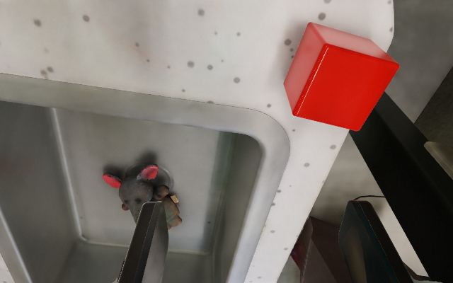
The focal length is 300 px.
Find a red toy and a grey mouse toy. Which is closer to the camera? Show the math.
Red toy: pixel (345, 76), depth ≈ 10.9 cm
Grey mouse toy: pixel (129, 189), depth ≈ 25.5 cm
Depths: 10.9 < 25.5
Closer: red toy
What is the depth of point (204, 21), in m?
0.13
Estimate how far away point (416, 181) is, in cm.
37.8
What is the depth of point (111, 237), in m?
0.33
